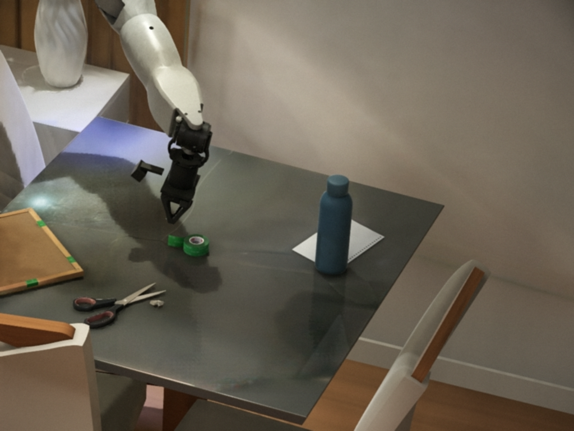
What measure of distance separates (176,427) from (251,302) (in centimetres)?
37.6

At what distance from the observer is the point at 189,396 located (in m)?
4.531

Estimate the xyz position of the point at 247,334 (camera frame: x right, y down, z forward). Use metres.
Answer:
(-0.079, 0.238, 4.131)

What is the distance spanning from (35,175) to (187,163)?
0.661 m

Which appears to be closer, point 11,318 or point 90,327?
point 11,318

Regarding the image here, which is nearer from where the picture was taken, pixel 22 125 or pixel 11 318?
pixel 11 318

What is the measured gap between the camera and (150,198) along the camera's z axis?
4557 millimetres

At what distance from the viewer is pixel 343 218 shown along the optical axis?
426.3 cm

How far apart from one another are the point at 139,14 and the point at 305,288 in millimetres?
689

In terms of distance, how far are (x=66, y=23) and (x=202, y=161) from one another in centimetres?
86.6

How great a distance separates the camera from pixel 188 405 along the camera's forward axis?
14.906 ft

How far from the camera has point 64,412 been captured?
4004mm

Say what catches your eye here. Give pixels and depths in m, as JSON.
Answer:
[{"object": "chair", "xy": [405, 395], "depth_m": 3.768}, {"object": "white ribbed vase", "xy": [66, 41], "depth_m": 5.004}, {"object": "green tape roll", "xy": [197, 246], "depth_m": 4.357}, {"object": "blue bottle", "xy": [334, 207], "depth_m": 4.247}]

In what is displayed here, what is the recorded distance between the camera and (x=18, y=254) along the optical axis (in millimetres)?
4305

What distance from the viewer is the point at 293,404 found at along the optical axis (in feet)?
12.925

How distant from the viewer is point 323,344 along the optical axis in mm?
4117

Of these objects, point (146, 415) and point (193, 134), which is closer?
point (193, 134)

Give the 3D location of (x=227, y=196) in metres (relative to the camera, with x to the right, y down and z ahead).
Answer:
(-0.133, -0.043, 4.585)
